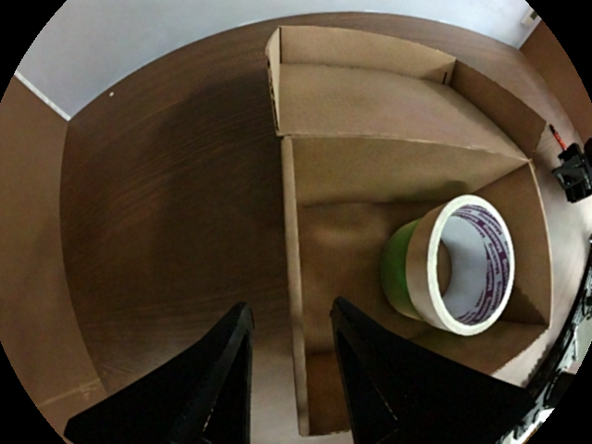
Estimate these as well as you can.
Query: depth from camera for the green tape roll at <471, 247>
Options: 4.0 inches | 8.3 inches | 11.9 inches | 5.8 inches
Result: 5.8 inches
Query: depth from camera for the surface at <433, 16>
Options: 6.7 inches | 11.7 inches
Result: 11.7 inches
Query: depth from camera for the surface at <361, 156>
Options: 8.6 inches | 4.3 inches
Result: 4.3 inches
